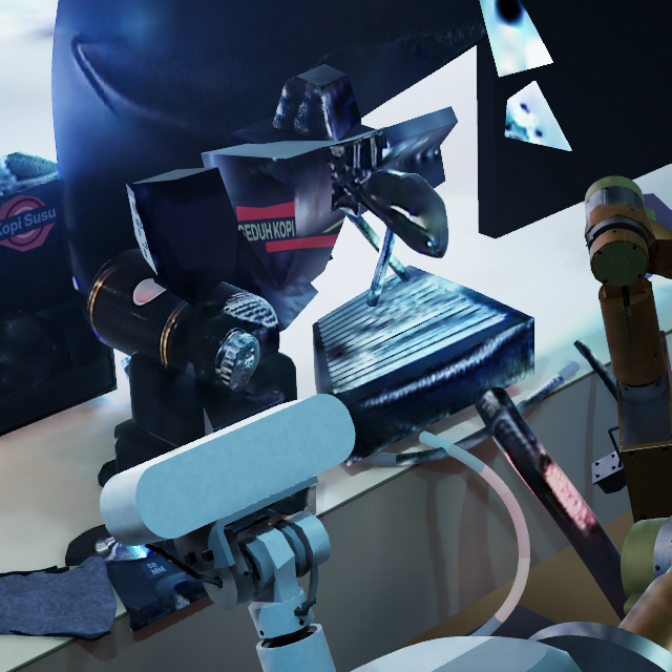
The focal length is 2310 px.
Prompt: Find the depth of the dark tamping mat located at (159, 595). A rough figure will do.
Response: 2.1 m.

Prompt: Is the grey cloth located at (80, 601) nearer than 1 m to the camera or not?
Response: No.

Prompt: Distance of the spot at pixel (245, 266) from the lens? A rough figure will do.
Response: 2.2 m.

